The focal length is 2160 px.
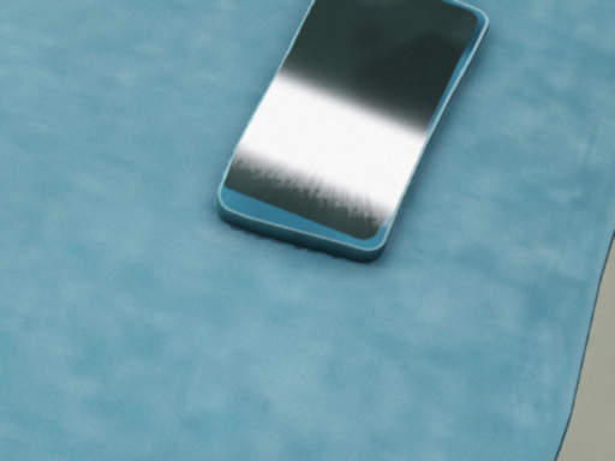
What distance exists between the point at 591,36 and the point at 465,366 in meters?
0.221

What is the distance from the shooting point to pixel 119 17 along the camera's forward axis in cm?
100.9

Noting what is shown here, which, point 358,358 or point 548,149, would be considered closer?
point 358,358

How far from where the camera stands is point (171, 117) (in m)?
0.972

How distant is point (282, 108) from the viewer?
0.972m

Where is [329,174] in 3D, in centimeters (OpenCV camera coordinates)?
(1.0, -2.5, 95.0)

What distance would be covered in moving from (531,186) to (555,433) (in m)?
0.137

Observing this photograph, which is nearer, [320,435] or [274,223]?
[320,435]

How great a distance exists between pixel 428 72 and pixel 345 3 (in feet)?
0.184

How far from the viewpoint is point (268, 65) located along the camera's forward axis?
1.002 meters

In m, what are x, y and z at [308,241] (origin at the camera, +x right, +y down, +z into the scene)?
(0.000, 0.005, 0.927)

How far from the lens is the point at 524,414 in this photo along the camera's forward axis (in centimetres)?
89.1

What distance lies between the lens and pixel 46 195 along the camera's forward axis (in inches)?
36.66

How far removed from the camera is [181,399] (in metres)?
0.871

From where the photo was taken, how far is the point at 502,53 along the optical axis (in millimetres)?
1031

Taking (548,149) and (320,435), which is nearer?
(320,435)

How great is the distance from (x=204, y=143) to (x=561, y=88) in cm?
17.8

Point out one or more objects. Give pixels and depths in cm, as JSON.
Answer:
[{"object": "black smartphone", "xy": [369, 150], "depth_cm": 96.3}]
